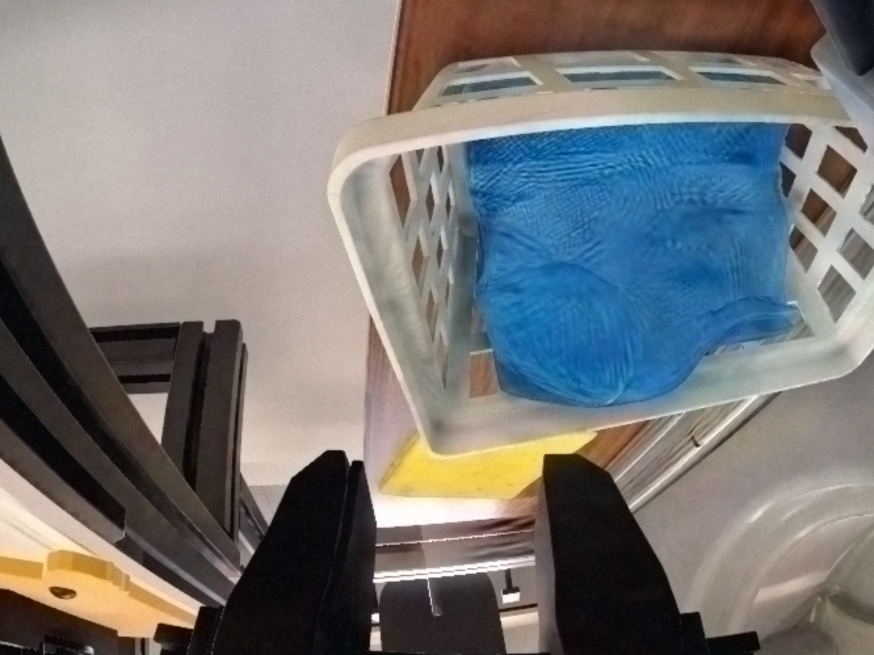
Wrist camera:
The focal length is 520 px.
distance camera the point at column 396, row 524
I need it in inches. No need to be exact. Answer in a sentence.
The camera is 16 inches from the point at column 396, row 524.
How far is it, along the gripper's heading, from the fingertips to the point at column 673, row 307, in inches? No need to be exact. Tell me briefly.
2 inches from the fingertips.
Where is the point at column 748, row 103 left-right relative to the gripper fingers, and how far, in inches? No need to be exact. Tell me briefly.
Roughly 2 inches right for the point at column 748, row 103.
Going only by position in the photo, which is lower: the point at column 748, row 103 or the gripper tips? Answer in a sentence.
The gripper tips are lower in the photo.
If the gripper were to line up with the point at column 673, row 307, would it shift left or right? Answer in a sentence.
The answer is right.
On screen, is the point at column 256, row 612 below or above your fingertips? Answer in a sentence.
The point at column 256, row 612 appears below the fingertips in the frame.
